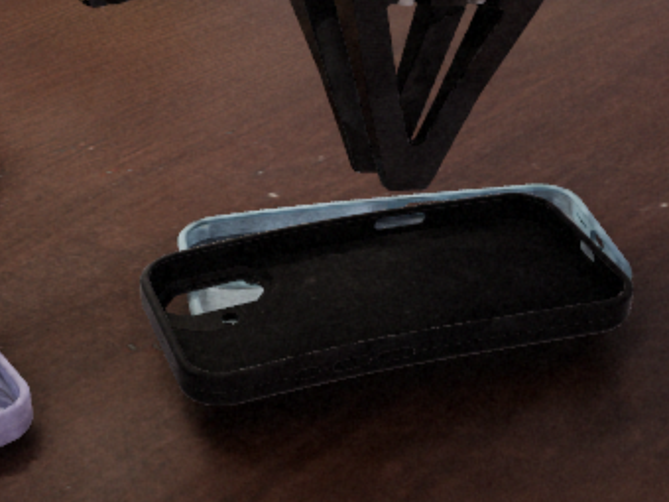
camera distance: point (551, 473) less than the black phone case near (477, 258)? Yes or no?
yes
Which is closer: point (46, 162), point (355, 382)?
point (355, 382)
Please identify which of point (38, 215) and point (124, 77) is nearest the camera.
point (38, 215)
